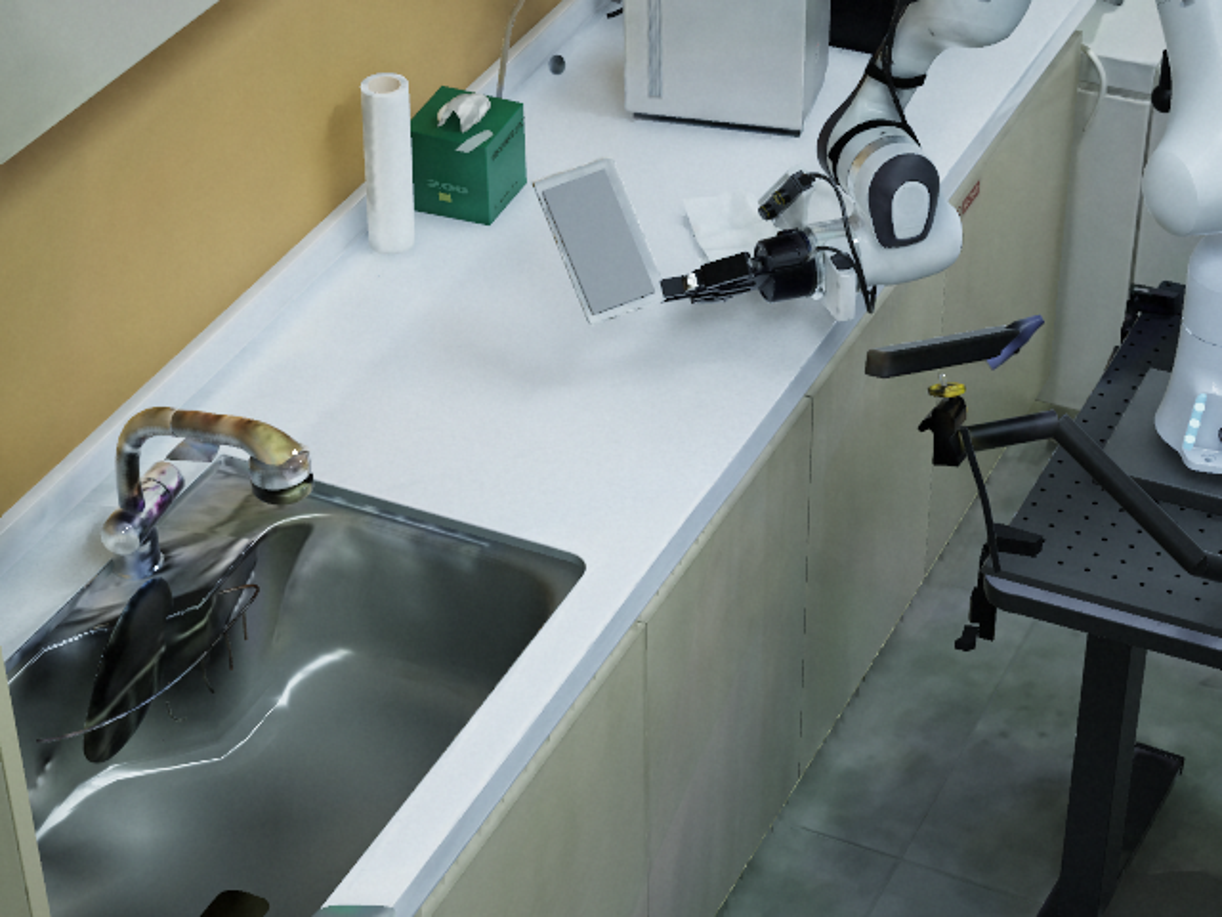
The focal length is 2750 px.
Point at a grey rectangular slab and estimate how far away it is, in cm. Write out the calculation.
Position in the image: (585, 201)
Opposite edges: (572, 168), (630, 313)
Size in pixels = sqrt((630 - 572)^2 + (313 - 168)^2) = 156 px
Physical size ≈ 17.7 cm
Depth = focal length * physical size / size in pixels = 2750 * 17.7 / 156 = 312.0 cm
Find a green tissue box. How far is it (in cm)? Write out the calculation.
Position in the image: (455, 144)
Opposite edges: (468, 91), (468, 221)
Size in pixels = 221 - 91 = 130 px
Physical size ≈ 16.1 cm
Depth = focal length * physical size / size in pixels = 2750 * 16.1 / 130 = 340.6 cm
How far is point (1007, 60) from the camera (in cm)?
375.4
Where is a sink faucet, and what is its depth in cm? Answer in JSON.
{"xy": [275, 478], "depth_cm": 260.9}
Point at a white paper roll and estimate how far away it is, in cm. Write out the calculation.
Position in the image: (384, 102)
Opposite edges: (383, 72), (393, 254)
Size in pixels = sqrt((393 - 383)^2 + (254 - 72)^2) = 182 px
Physical size ≈ 22.4 cm
Depth = focal length * physical size / size in pixels = 2750 * 22.4 / 182 = 338.5 cm
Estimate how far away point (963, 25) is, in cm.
298.3
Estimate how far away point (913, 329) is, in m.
3.59
